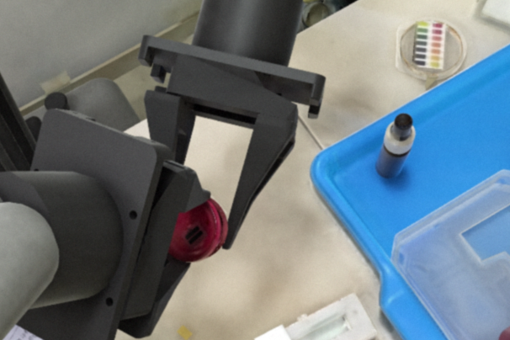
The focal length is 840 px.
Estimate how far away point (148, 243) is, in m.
0.372
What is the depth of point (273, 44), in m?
0.458
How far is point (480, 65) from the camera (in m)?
0.644
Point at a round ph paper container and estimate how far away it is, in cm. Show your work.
Location: (427, 44)
Endpoints: (398, 29), (458, 68)
Size in pixels = √((458 − 398)² + (68 − 29)²) = 72 px
Real size ≈ 5.7 cm
Distance from the camera = focal length × real size / size in pixels = 840 × 5.7 / 72 = 66.5 cm
